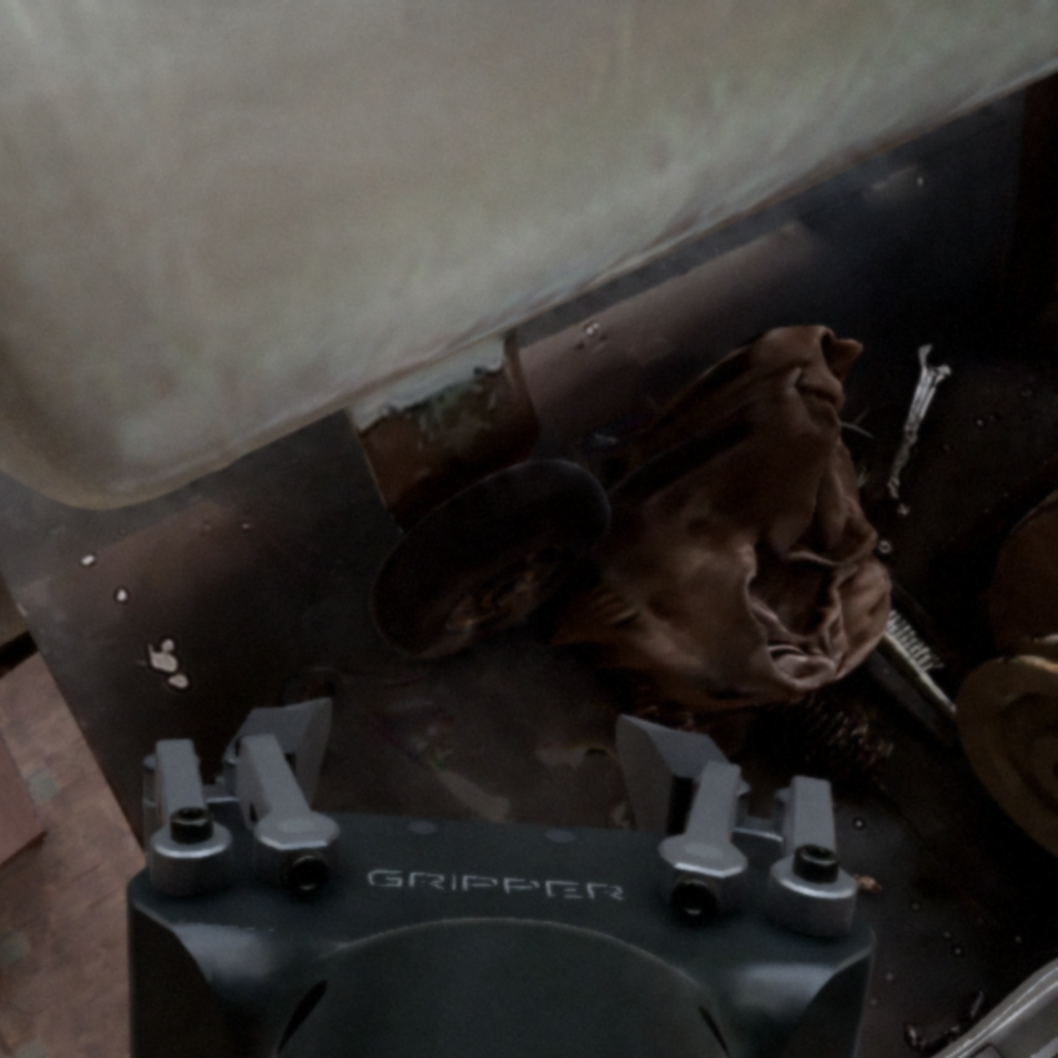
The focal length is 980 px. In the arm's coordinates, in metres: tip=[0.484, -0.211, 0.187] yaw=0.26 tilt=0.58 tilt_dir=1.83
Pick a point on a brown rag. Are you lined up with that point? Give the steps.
Brown rag: pixel (780, 614)
Where the gripper would land: (446, 833)
Gap right in the picture ≈ 0.129 m
Gap up in the picture ≈ 0.088 m
Picture right, in the arm's axes = (cos(yaw), sin(yaw)) = (cos(0.26), sin(0.26)) = (0.966, 0.257)
Picture up, in the arm's axes = (-sin(yaw), cos(yaw)) = (-0.257, 0.966)
Move = gap right × picture right + gap up × picture up = 0.129 × (0.966, 0.257) + 0.088 × (-0.257, 0.966) = (0.102, 0.118) m
New position = tip + move = (0.484, -0.211) + (0.102, 0.118) = (0.586, -0.093) m
Length of the move = √(0.102² + 0.118²) = 0.156 m
Lined up (within 0.02 m)? 0.156 ≥ 0.02, so no
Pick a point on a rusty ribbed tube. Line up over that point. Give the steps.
Rusty ribbed tube: pixel (840, 733)
Where the gripper would land: (446, 833)
Gap right in the picture ≈ 0.169 m
Gap up in the picture ≈ 0.051 m
Picture right, in the arm's axes = (cos(yaw), sin(yaw)) = (cos(0.26), sin(0.26)) = (0.966, 0.257)
Picture up, in the arm's axes = (-sin(yaw), cos(yaw)) = (-0.257, 0.966)
Move = gap right × picture right + gap up × picture up = 0.169 × (0.966, 0.257) + 0.051 × (-0.257, 0.966) = (0.150, 0.093) m
New position = tip + move = (0.484, -0.211) + (0.150, 0.093) = (0.634, -0.118) m
Length of the move = √(0.150² + 0.093²) = 0.176 m
Already lined up (within 0.02 m)? 0.176 ≥ 0.02, so no
